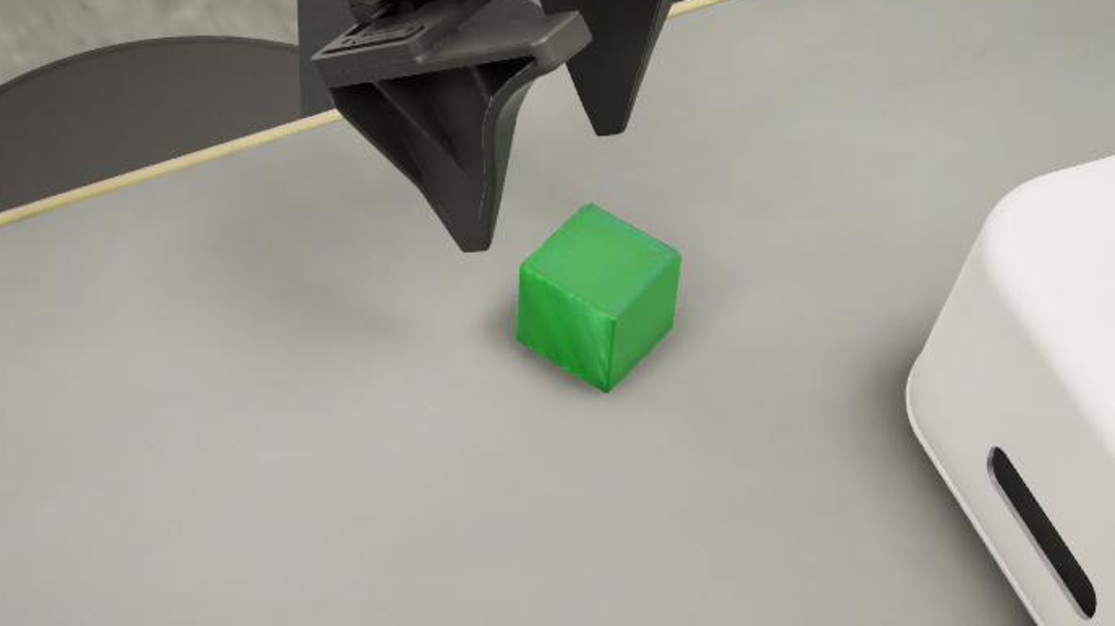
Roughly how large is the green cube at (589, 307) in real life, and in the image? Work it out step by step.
Actual size ≈ 5.3 cm
Edges: (556, 363), (636, 228)
Size in pixels = sqrt((636 - 556)^2 + (363 - 228)^2) = 157 px
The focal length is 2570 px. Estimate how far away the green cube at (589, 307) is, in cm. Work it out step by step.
Distance from the camera = focal length * actual size / size in pixels = 2570 * 5.3 / 157 = 86.8 cm
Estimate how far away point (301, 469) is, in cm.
83.9
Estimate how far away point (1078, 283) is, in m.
0.782
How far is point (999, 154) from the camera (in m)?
0.951
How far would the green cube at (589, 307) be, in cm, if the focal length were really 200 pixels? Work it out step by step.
Distance from the camera = focal length * actual size / size in pixels = 200 * 5.3 / 157 = 6.8 cm
